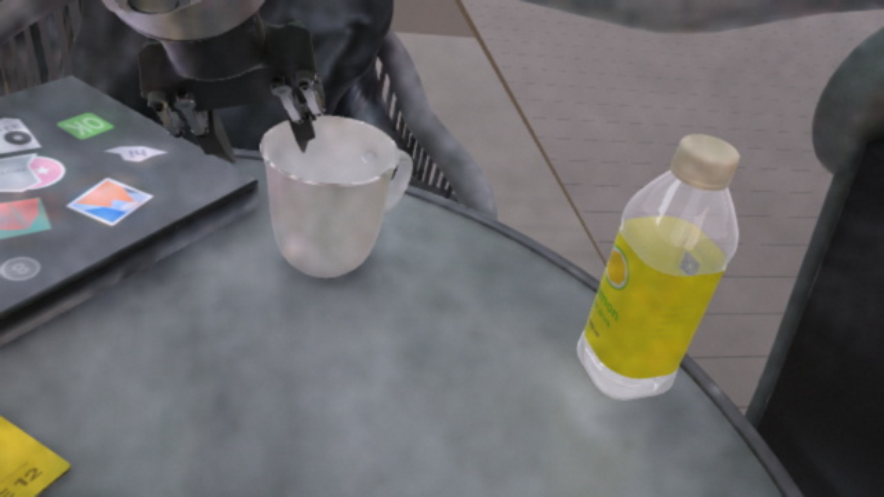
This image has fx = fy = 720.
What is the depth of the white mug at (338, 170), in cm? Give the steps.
True size ≈ 11.6 cm
Edges: (330, 116), (354, 269)
Apparent size = √((354 − 330)² + (269 − 116)²) = 155 px
Depth = focal length × true size ÷ apparent size = 720 × 11.6 ÷ 155 = 53.9 cm
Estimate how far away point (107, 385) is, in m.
0.433
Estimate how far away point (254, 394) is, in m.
0.443
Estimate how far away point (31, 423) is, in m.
0.405
